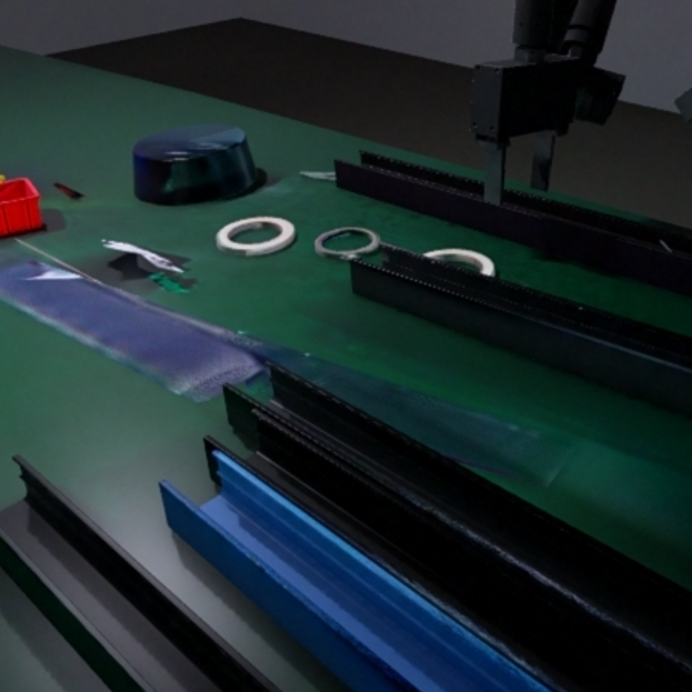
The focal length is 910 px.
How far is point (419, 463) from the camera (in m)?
0.748
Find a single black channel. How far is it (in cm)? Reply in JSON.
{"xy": [206, 682], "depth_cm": 60.0}
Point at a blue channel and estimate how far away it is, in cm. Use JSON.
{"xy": [326, 586], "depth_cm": 66.6}
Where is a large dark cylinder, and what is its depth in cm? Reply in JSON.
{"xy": [176, 166], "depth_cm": 139.1}
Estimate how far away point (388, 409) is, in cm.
86.5
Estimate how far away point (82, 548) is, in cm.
72.3
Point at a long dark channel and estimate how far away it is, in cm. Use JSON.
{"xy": [549, 225], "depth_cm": 112.4}
